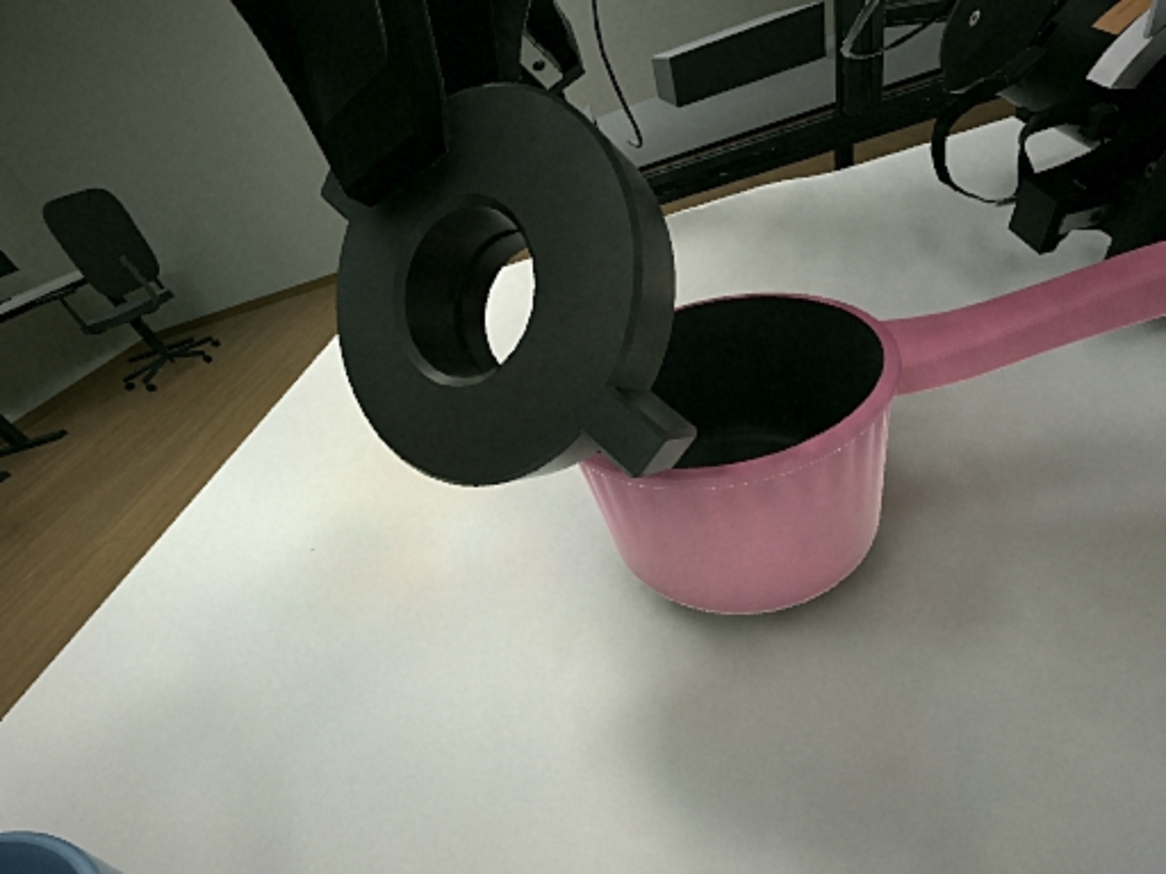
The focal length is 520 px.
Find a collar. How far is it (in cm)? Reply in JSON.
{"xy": [565, 388], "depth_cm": 8.1}
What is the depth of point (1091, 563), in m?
0.12
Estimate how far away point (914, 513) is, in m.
0.15
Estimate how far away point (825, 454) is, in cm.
10.3
